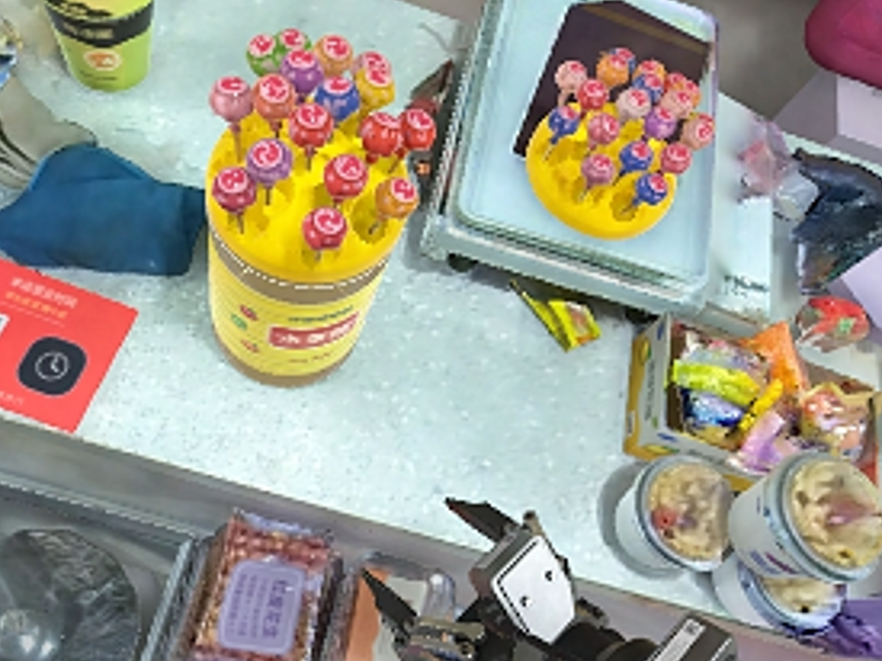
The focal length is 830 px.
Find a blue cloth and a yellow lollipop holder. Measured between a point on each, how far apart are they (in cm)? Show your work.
Blue cloth: pixel (97, 235), depth ≈ 72.9 cm
Yellow lollipop holder: pixel (617, 178), depth ≈ 68.9 cm
Difference in the image plane ≈ 45.0 cm
Depth difference = 72.9 - 68.9 = 4.0 cm
Straight-line distance = sqrt(difference in the image plane^2 + depth difference^2) = sqrt(45.0^2 + 4.0^2) = 45.2 cm
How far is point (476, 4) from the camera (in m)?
1.981
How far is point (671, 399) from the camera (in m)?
0.805
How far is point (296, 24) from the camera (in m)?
0.908
